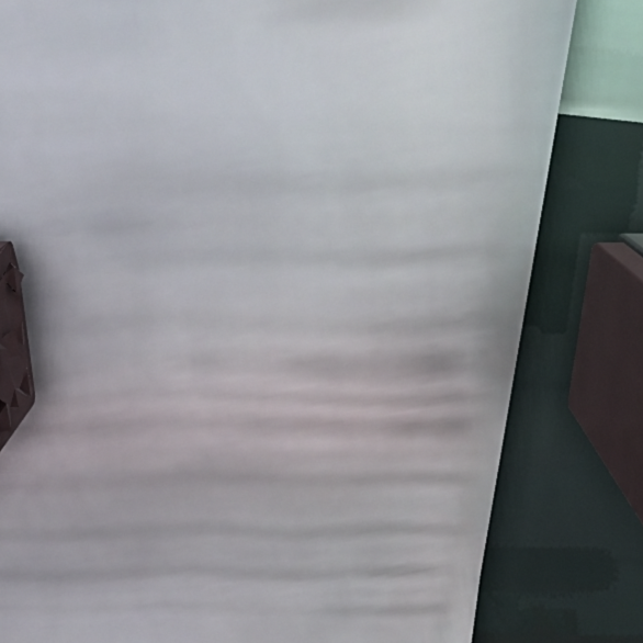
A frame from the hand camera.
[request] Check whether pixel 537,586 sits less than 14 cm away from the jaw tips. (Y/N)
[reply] Y
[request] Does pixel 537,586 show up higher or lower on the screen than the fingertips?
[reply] lower
